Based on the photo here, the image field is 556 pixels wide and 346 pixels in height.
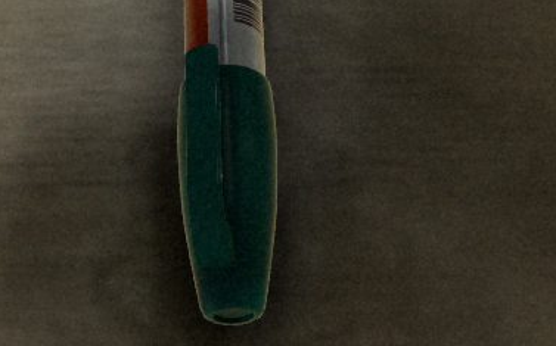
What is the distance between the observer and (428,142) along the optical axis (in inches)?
9.26

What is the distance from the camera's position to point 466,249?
224mm

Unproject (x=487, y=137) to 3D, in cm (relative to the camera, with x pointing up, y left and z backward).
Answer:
(0.8, -4.5, -23.6)

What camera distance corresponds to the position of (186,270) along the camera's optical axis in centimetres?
21.9

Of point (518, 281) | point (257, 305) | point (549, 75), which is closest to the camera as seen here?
point (257, 305)

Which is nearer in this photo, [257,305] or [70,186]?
[257,305]

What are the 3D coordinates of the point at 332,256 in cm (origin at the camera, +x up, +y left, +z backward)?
(-1.7, -1.1, -22.2)

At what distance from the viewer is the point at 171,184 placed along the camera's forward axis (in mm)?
228

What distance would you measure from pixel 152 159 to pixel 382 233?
5.1 centimetres

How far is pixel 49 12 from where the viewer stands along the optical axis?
0.815 feet

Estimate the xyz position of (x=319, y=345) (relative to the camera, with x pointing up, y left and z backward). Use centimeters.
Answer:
(-3.4, -0.8, -21.3)

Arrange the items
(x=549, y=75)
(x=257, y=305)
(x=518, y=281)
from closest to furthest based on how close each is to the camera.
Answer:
1. (x=257, y=305)
2. (x=518, y=281)
3. (x=549, y=75)

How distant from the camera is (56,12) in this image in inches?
9.78

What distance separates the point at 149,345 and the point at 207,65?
0.056 meters

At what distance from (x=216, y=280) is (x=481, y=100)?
78 mm

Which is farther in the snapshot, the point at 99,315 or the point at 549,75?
the point at 549,75

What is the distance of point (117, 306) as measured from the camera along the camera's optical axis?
215 millimetres

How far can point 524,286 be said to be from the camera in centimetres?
22.0

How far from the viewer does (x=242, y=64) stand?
0.726 ft

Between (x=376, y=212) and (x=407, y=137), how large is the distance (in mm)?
20

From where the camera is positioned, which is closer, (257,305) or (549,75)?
(257,305)

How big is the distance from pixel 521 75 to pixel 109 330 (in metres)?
0.107
